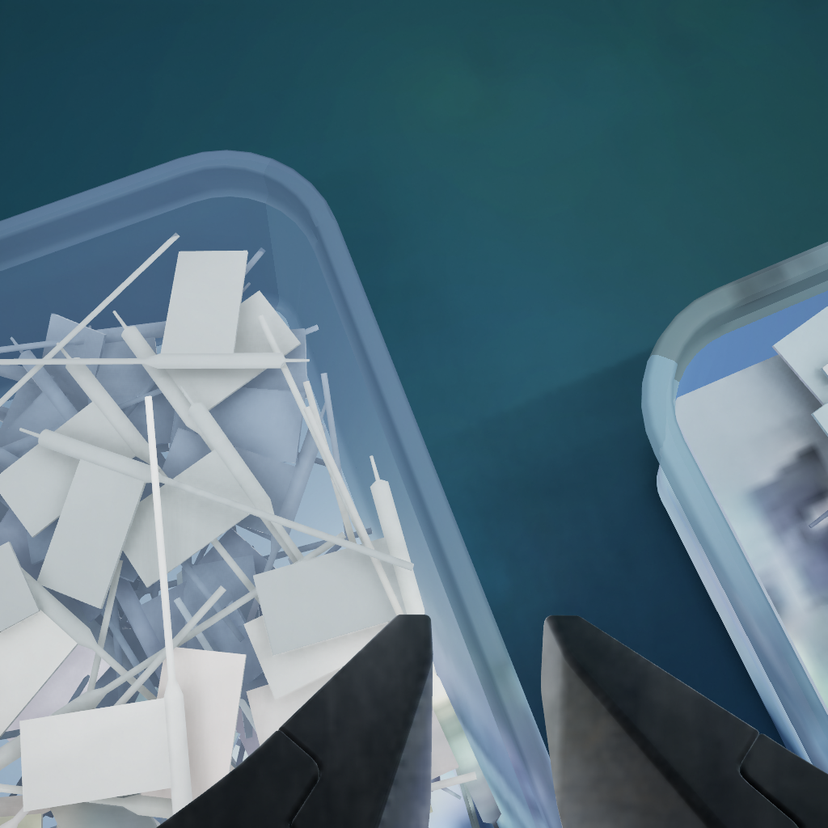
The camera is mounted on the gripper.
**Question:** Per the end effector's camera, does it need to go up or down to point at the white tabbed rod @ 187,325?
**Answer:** up

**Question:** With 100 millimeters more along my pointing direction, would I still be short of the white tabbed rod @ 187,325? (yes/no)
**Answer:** No

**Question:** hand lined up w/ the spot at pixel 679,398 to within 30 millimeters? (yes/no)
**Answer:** No

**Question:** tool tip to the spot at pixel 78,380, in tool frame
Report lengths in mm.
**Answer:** left 77, up 16 and forward 81

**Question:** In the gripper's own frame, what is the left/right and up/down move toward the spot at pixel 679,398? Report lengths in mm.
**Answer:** right 38 and up 19

